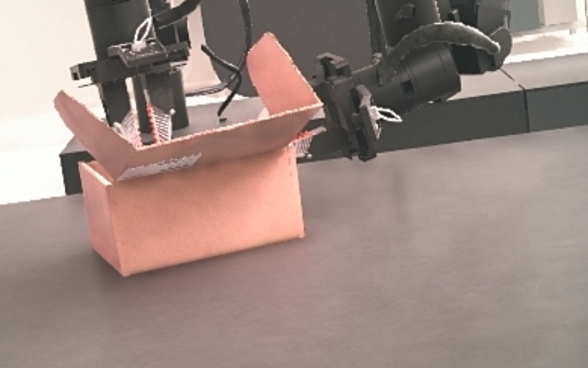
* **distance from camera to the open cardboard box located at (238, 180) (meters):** 1.31
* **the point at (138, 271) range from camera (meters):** 1.30
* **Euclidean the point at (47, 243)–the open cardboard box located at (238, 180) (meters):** 0.25
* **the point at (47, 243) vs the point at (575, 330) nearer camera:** point at (575, 330)
